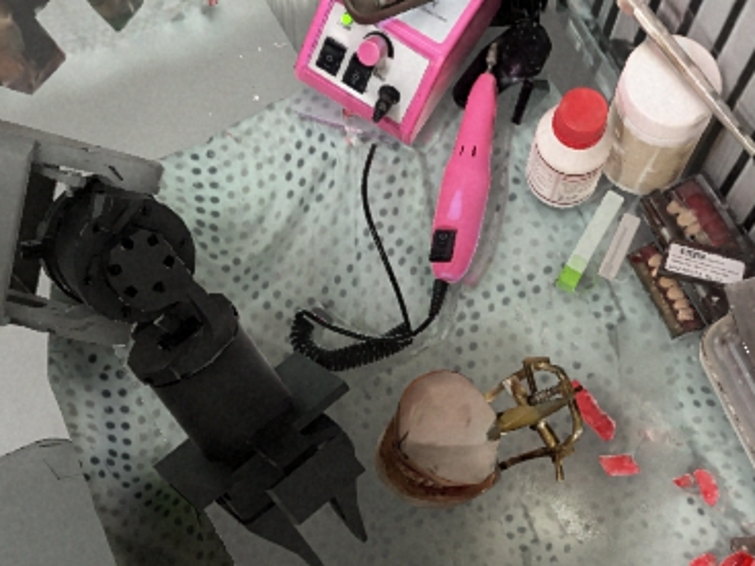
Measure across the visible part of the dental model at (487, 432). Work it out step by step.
True size ≈ 12.5 cm
Edge pixels: (375, 449), (582, 419)
Apparent size = √((582 - 375)² + (449 - 419)²) = 209 px
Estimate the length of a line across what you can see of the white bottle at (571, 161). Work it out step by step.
True size ≈ 4.3 cm
Edge pixels: (531, 147), (600, 172)
Apparent size = √((600 - 531)² + (172 - 147)²) = 73 px
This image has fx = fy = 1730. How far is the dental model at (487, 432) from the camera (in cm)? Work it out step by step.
Depth = focal length × true size / apparent size = 1730 × 12.5 / 209 = 103.5 cm
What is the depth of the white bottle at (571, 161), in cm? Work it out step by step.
Depth = focal length × true size / apparent size = 1730 × 4.3 / 73 = 101.9 cm
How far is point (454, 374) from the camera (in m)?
0.995
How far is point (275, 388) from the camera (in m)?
0.904
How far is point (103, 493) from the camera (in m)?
1.076
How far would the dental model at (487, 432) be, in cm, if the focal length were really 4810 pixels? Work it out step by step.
Depth = focal length × true size / apparent size = 4810 × 12.5 / 209 = 287.7 cm
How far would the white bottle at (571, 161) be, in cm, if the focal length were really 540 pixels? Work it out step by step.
Depth = focal length × true size / apparent size = 540 × 4.3 / 73 = 31.8 cm
